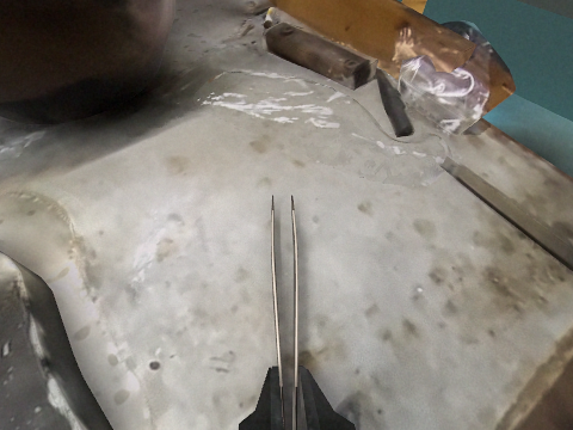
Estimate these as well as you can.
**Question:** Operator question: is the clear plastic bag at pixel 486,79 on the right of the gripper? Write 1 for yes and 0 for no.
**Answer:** 1

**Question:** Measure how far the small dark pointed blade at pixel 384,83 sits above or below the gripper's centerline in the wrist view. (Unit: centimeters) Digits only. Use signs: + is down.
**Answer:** -15.0

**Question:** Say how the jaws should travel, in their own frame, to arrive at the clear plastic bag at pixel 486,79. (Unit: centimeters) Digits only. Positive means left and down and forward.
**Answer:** -15.0, -14.5, 11.6

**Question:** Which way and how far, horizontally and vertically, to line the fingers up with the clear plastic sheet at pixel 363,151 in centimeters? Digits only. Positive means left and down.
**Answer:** -5.7, -9.4

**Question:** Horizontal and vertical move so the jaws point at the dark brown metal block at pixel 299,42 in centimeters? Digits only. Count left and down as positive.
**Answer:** -2.0, -18.8

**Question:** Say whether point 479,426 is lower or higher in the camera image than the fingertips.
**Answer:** lower

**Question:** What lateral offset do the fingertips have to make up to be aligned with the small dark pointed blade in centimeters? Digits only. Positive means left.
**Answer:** -8.9

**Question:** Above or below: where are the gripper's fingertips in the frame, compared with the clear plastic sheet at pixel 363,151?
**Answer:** below

